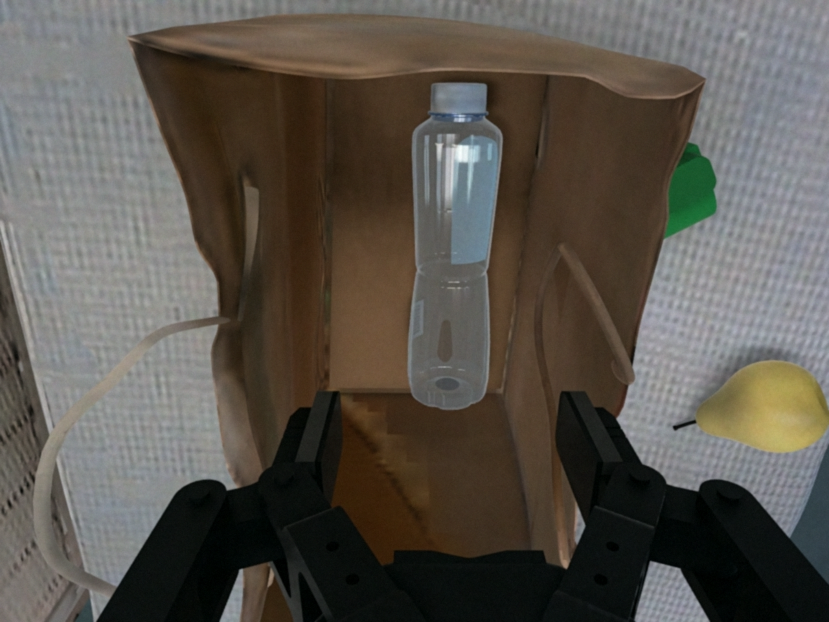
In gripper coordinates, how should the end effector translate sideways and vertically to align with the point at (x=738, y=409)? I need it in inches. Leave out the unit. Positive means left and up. -9.8, -5.9
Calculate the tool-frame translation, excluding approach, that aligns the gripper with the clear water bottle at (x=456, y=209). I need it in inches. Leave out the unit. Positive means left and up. -0.7, 0.6
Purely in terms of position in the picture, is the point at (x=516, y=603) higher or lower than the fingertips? lower
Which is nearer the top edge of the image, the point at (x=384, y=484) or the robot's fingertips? the robot's fingertips
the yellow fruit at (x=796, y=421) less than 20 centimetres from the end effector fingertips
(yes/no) no
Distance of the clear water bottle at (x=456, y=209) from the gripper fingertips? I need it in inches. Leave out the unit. 8.5
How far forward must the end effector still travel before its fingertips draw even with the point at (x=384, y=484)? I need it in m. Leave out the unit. 0.162
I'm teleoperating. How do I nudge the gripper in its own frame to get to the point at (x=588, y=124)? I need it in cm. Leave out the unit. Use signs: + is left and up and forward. -8.3, 7.3, 17.0
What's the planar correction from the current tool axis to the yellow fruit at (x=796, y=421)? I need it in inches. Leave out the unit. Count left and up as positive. -11.0, -5.7
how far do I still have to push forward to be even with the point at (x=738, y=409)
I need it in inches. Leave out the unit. 9.3
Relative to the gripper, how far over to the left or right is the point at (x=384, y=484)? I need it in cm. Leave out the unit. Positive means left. 3.2
